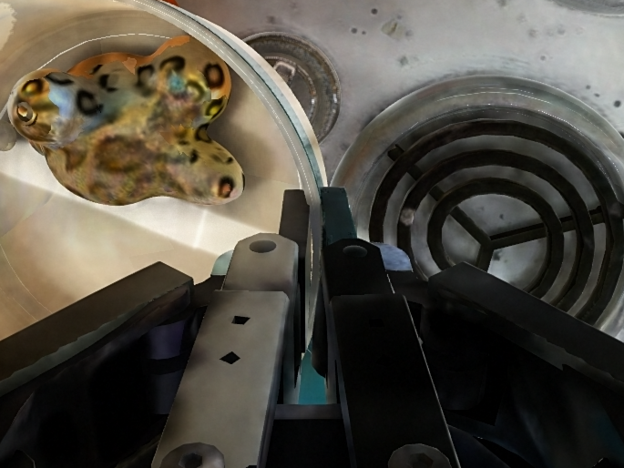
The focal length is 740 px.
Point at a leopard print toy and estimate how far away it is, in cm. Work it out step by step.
Position in the image: (127, 105)
Edge pixels: (101, 54), (123, 205)
Span in pixels = √((123 - 101)² + (205 - 54)²) = 153 px
Actual span ≈ 4.3 cm
Distance = focal length × actual span / span in pixels = 740 × 4.3 / 153 = 20.8 cm
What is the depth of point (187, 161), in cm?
20.4
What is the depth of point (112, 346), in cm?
11.8
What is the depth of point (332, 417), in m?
0.11
